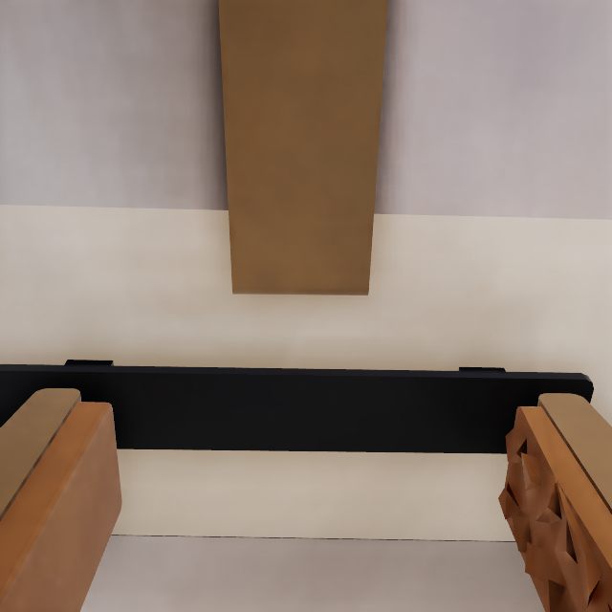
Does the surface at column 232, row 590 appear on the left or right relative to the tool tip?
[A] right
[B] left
B
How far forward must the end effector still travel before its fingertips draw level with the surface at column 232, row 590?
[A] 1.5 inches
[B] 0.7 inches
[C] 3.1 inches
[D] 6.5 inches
B
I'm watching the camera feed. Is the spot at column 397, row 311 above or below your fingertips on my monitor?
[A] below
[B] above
B
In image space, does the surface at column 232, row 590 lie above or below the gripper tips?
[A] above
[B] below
B
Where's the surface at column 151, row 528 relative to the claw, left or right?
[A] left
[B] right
A
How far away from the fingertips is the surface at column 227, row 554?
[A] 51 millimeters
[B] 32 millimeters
B
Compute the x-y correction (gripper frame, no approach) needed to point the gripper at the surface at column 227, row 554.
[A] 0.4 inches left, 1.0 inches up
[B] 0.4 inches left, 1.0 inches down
B
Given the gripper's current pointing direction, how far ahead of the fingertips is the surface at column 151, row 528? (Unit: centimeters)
1.5 centimeters
